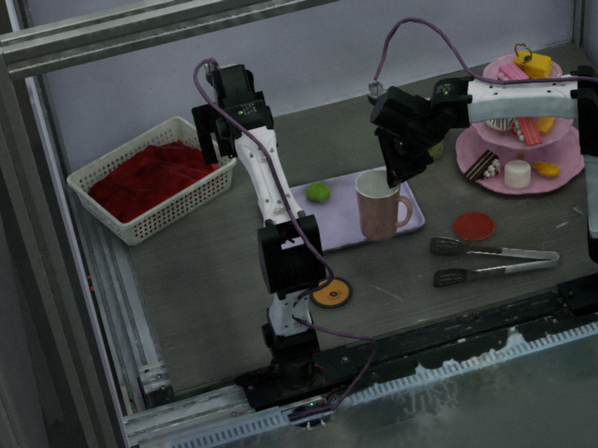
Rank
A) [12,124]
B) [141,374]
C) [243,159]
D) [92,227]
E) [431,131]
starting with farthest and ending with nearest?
[92,227] > [141,374] > [431,131] > [243,159] > [12,124]

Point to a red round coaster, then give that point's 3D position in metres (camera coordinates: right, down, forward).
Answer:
(476, 228), at (0.350, 0.009, 2.655)

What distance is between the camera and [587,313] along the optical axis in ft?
8.10

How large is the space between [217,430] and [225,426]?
0.01 meters

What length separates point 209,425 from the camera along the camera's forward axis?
7.698ft

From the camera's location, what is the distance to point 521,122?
2.68 m

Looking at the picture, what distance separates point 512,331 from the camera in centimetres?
244.6

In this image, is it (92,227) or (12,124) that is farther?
(92,227)

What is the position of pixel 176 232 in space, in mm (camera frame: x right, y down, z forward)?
(-249, 18, 2730)

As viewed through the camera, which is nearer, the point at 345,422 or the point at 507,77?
the point at 345,422

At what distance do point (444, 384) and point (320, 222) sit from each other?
495mm

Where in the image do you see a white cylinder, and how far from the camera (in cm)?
(513, 169), 269.5 cm

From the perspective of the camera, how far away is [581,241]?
2.61 meters

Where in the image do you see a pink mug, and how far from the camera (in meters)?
(371, 185), 2.485 meters

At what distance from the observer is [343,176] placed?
2784mm

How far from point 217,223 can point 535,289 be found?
2.160ft

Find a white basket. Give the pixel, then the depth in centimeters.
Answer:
(177,122), 289.3 centimeters

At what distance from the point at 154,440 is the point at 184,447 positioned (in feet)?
0.18

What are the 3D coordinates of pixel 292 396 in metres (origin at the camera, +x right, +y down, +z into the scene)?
(-0.011, 0.305, 2.371)

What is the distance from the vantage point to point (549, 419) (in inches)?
90.20

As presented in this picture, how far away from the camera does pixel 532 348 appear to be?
241.1 centimetres
